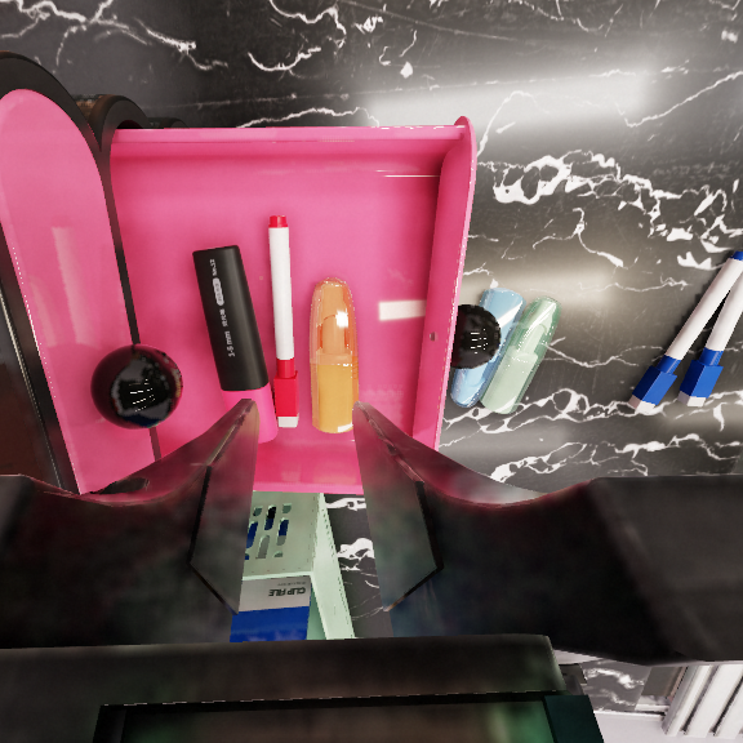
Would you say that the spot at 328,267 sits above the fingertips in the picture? Yes.
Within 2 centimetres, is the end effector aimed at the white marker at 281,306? No.
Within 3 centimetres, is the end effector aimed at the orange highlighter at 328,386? No.
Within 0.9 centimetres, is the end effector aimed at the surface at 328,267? No.
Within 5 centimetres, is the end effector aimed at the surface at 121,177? No.
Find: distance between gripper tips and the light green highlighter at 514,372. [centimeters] 20.4
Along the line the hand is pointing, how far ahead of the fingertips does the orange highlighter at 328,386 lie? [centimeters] 5.1
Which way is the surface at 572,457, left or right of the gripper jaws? right
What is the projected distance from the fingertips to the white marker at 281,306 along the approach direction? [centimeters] 7.6
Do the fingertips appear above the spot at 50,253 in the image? No.
